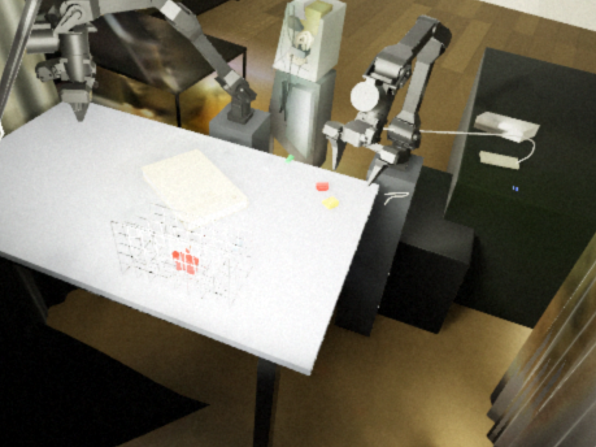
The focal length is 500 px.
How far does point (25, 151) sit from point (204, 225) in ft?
1.775

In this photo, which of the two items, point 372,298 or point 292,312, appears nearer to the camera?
point 292,312

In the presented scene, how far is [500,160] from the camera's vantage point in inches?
68.74

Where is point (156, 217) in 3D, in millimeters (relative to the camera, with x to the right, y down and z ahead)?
(-329, -15, 1201)

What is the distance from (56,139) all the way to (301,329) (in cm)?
87.3

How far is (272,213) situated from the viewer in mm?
1243

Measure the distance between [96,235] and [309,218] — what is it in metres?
0.485

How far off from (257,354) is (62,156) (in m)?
0.767

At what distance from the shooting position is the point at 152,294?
1.043 meters

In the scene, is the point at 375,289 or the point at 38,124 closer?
the point at 38,124

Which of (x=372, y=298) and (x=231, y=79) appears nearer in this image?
(x=231, y=79)

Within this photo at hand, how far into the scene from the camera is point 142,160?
135.1cm

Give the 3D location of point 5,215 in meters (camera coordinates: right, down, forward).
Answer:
(-0.651, -0.020, 1.170)

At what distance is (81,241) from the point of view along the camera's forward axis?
1.131 meters

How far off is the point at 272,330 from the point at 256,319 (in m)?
0.041

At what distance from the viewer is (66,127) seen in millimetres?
1427

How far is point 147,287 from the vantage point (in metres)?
1.054

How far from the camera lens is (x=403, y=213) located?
1464mm

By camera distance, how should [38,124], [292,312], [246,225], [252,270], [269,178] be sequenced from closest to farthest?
[292,312] → [252,270] → [246,225] → [269,178] → [38,124]

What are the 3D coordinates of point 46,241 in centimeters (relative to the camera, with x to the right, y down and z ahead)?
(-54.0, 3.6, 112.4)

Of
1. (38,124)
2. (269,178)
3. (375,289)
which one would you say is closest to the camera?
(269,178)

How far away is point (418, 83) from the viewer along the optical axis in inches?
49.06

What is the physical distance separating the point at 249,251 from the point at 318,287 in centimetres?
18.1
